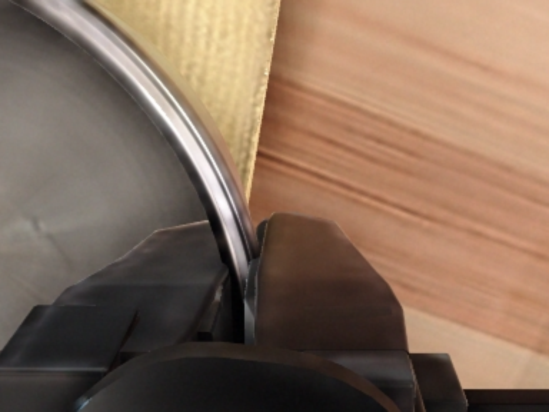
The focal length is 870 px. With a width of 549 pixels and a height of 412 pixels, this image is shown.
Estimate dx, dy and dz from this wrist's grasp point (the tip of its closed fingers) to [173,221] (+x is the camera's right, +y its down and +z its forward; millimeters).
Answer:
(-10, -8, 8)

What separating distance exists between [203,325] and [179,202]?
1.85 inches

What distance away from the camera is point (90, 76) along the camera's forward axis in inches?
4.89

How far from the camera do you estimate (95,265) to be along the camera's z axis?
133 millimetres

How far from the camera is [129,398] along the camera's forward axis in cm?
6.4

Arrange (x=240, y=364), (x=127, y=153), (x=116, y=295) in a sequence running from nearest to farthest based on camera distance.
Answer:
1. (x=240, y=364)
2. (x=116, y=295)
3. (x=127, y=153)

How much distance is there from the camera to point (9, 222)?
13.2 cm

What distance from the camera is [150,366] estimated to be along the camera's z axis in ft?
0.207

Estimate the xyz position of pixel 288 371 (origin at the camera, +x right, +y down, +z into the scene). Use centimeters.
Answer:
(0.1, 1.2, 6.3)

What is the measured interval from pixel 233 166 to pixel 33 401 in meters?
0.058

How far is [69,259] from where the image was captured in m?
0.133

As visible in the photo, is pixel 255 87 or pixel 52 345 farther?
pixel 255 87

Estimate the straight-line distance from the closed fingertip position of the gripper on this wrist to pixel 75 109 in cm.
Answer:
3.5

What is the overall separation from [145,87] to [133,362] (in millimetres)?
39

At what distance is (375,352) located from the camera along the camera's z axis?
0.072 meters

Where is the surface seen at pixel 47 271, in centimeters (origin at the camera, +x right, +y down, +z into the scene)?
(-3.5, 1.0, 13.4)

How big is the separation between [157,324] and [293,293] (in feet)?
0.044

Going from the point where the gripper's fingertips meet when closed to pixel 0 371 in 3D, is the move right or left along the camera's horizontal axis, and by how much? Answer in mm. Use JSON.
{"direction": "left", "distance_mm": 17}

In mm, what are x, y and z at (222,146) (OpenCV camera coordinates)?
(-7, -8, 118)

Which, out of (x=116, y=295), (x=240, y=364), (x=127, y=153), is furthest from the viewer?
(x=127, y=153)

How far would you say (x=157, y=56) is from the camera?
0.115m

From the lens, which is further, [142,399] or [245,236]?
[245,236]

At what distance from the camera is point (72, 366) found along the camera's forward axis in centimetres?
7.0

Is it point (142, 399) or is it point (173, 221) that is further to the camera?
point (173, 221)

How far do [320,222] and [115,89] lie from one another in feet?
0.120
